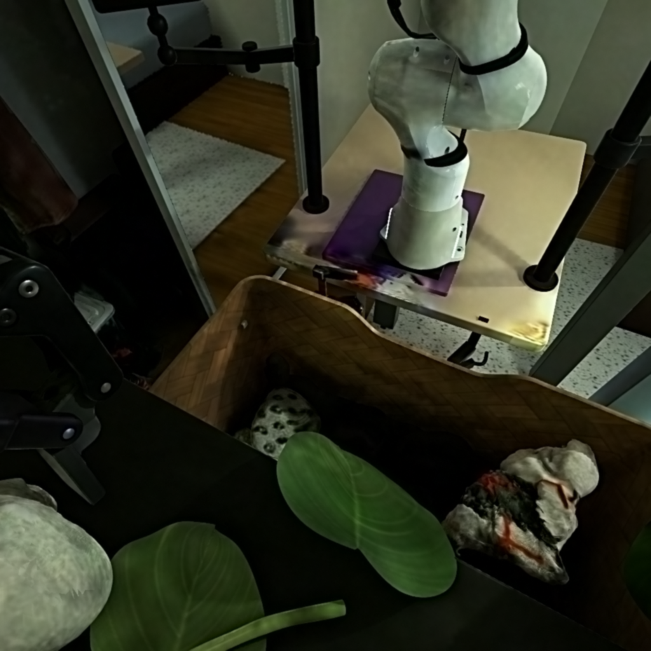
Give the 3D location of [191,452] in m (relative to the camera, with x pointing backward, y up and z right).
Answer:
(-0.205, -0.064, -0.068)

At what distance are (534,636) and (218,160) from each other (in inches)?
60.67

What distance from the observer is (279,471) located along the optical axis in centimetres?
16.2

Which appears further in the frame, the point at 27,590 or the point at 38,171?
the point at 38,171

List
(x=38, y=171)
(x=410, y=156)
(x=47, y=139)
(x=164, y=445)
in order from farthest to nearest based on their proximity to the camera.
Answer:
(x=47, y=139) → (x=38, y=171) → (x=410, y=156) → (x=164, y=445)

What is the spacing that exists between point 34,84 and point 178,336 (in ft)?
3.685

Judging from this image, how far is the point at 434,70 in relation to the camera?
1.848ft

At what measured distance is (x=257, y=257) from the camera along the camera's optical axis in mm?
1954

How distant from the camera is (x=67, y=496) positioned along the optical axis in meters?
0.194

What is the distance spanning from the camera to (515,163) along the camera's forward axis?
1070mm

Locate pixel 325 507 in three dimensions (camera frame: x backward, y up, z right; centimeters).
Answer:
(-15.5, -7.0, 0.0)

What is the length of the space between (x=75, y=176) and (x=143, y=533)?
76.77 inches

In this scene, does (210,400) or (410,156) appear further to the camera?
(410,156)

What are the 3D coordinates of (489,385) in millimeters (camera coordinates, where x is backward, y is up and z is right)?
(-300, -44, 121)

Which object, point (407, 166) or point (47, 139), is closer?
point (407, 166)

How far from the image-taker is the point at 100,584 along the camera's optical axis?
0.149 m

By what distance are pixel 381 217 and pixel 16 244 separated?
929 mm

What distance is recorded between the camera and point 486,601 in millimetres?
166

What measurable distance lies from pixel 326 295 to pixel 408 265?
8.01 inches

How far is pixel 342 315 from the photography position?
0.323m

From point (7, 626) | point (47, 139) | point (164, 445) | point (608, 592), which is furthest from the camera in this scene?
point (47, 139)

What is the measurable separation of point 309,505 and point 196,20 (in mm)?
1408

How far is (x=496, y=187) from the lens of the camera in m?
1.021
